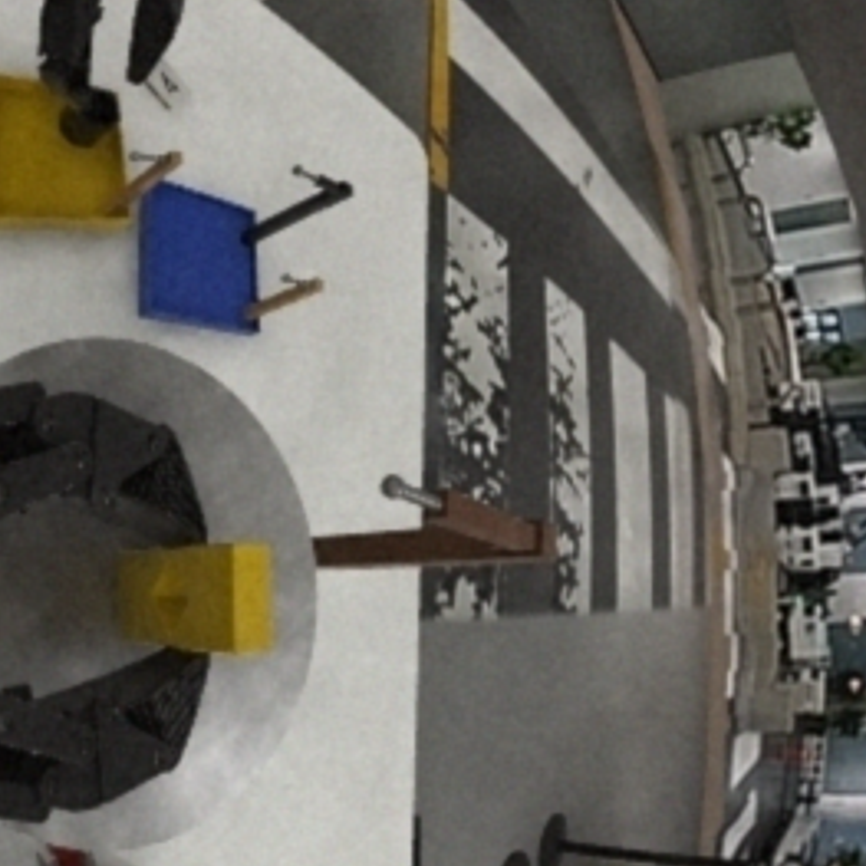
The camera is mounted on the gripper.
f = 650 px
1. What move in the plane normal to the approach direction makes the tool tip face the yellow tray at x=47, y=153 head-on? (in inches)
8.0 inches left / 12.0 inches up
2. Looking at this wrist-camera photo, should the end effector go up or down to be pointed right at the hanging stand at x=419, y=544?
up
3. How far left or right of the fingertips is the hanging stand at x=419, y=544? (in inches)
2.1 inches right
4. For the tool to point directly at the blue tray at x=172, y=268, does it move up or down in the camera picture?
up
5. How far does the camera sit from the hanging stand at x=419, y=544? (in inches)
~15.9 inches
6. What's the depth of the yellow tray at x=47, y=153 in this frame? (in inches)
~14.5 inches
